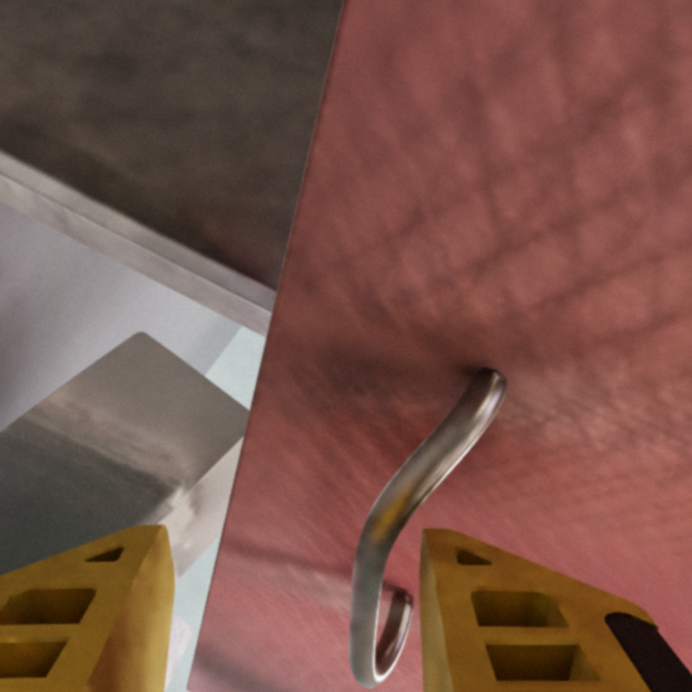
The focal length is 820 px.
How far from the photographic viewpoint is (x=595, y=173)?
84 millimetres

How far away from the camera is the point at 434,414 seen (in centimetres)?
12.5

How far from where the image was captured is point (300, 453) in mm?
151

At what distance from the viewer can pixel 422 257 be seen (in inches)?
4.05

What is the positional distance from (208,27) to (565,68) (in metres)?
0.569

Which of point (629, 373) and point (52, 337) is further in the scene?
point (52, 337)

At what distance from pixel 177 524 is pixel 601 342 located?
925 millimetres

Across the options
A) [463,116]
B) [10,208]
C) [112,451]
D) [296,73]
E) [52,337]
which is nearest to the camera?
[463,116]

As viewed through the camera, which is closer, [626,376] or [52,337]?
[626,376]

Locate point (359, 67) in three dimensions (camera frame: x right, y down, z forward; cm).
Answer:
(0.1, -2.9, 8.7)

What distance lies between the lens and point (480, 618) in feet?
0.357

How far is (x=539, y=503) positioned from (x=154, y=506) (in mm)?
869

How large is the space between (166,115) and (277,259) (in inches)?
5.32

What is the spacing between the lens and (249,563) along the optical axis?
0.200m

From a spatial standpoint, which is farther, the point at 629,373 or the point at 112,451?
the point at 112,451

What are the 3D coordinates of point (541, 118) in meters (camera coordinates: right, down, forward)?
(0.020, -0.023, 0.082)

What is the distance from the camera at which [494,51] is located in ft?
0.260

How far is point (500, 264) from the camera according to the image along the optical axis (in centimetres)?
9.8

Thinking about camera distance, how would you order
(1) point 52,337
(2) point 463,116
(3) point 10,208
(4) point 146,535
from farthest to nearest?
1. (1) point 52,337
2. (3) point 10,208
3. (4) point 146,535
4. (2) point 463,116

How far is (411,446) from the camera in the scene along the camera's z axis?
5.27 inches

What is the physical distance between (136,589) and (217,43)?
1.776 ft

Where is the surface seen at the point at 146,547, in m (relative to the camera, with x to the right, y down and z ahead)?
(-0.028, 0.029, 0.117)

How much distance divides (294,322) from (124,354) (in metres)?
0.985
